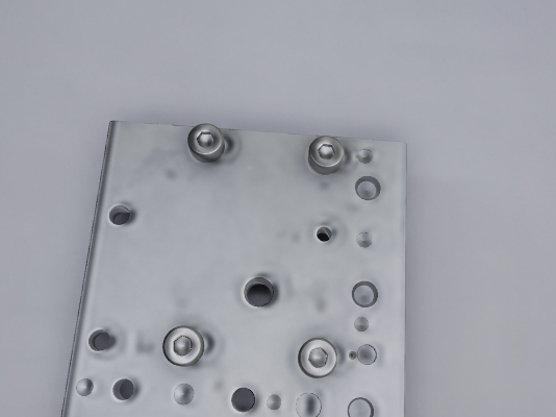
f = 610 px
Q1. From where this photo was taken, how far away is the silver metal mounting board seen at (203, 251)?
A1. Roughly 23 cm.

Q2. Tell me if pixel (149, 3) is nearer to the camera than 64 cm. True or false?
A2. True

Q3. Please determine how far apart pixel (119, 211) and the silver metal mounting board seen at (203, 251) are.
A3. It's about 4 cm.

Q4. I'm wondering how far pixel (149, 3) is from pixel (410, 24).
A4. ~13 cm

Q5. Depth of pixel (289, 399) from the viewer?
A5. Around 21 cm.

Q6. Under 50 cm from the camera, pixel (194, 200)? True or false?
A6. True

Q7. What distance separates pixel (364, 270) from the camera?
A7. I'd estimate 22 cm.

